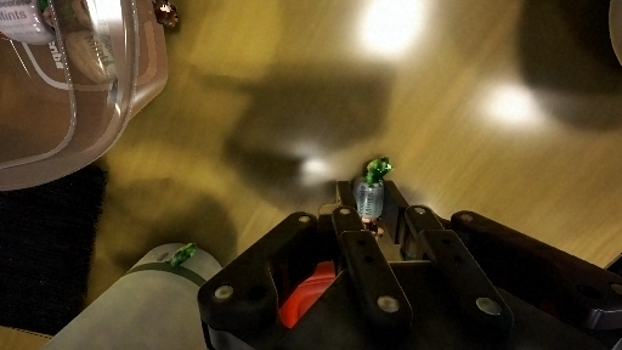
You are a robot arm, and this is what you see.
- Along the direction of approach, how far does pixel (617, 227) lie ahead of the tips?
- 5 mm
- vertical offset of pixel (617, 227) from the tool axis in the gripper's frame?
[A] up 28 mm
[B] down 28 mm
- B
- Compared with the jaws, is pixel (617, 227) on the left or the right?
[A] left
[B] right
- B
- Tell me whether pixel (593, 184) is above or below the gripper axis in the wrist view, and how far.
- up 5 mm
